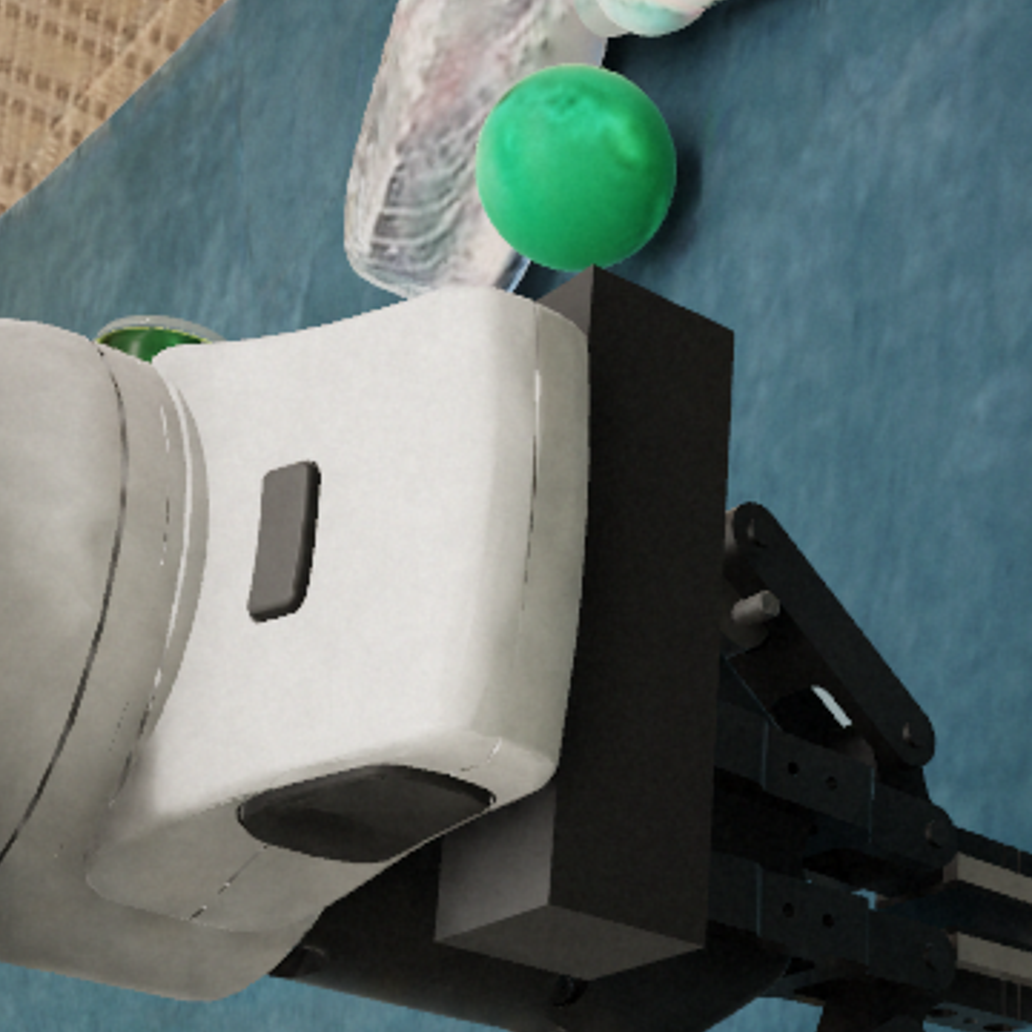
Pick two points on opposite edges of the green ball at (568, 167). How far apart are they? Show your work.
Real size ≈ 6.2 cm
Opposite edges: (476, 167), (676, 167)
Size in pixels = 676 − 476 = 200 px
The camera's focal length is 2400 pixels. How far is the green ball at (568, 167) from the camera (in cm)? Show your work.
Depth = focal length × real size ÷ size in pixels = 2400 × 6.2 ÷ 200 = 74.4 cm
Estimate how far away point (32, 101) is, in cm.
148.4
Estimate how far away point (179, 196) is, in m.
1.11
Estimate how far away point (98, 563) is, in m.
0.30
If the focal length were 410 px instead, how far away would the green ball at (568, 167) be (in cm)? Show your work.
Depth = focal length × real size ÷ size in pixels = 410 × 6.2 ÷ 200 = 12.7 cm
